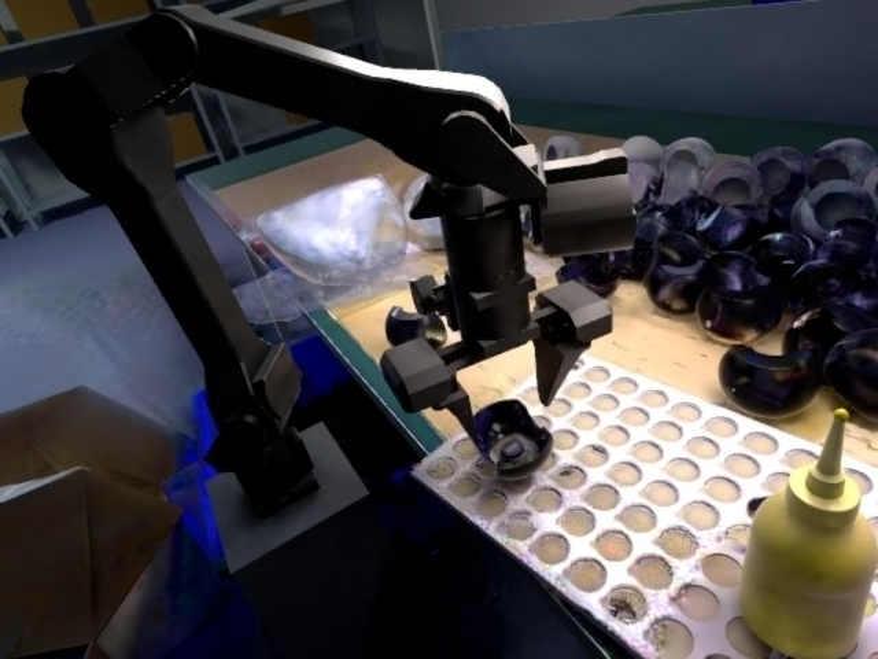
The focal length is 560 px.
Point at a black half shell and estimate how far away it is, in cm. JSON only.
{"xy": [751, 317], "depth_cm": 58.2}
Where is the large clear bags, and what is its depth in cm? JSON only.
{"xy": [328, 229], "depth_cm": 93.2}
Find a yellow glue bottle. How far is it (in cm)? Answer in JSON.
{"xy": [803, 618], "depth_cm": 33.1}
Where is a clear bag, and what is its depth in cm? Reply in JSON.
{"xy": [310, 290], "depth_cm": 90.3}
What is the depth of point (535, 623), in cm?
114.0
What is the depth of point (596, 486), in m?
0.487
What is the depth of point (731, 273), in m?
0.676
